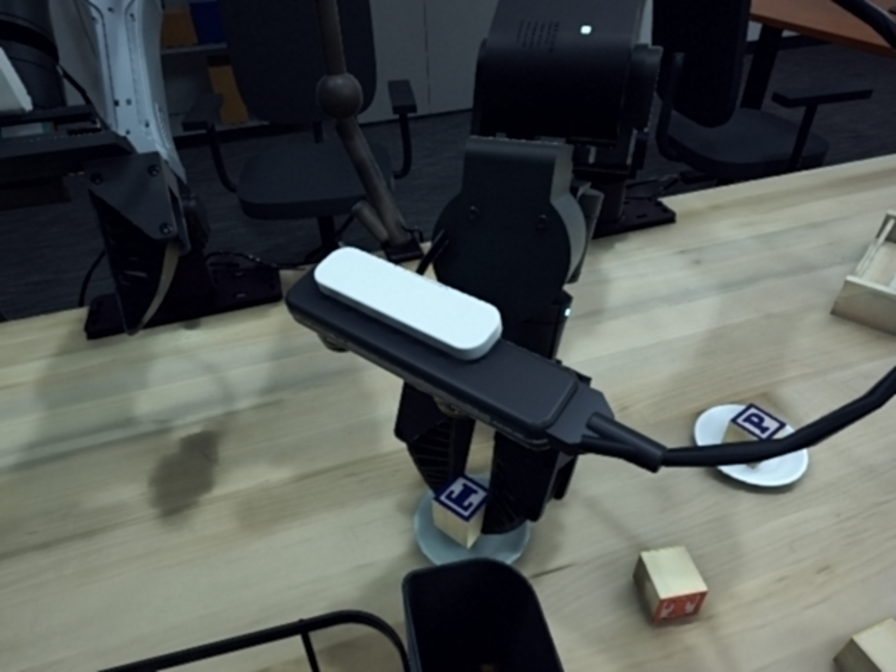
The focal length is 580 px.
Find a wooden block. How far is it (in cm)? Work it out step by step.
Position in the image: (468, 508)
Edges: (444, 533), (479, 483)
Size in pixels = √((479 - 444)² + (533 - 483)²) = 61 px
True size ≈ 4.1 cm
Depth = focal length · true size / size in pixels = 580 · 4.1 / 61 = 39.0 cm
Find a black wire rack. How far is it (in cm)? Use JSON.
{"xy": [223, 647], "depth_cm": 25.9}
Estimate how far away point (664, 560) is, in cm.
35.4
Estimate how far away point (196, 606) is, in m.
0.372
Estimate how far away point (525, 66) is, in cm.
27.2
